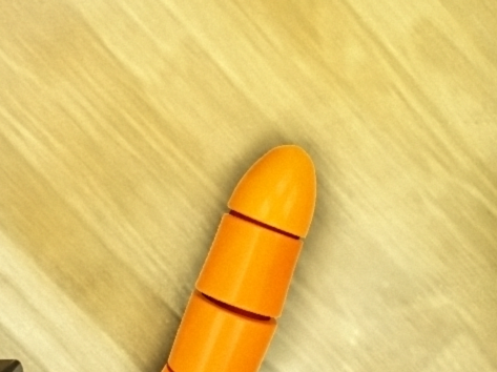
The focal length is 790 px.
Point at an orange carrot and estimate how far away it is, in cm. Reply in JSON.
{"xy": [207, 355], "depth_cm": 29.3}
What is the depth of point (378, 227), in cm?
32.5
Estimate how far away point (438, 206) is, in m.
0.325
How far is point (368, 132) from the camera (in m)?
0.320
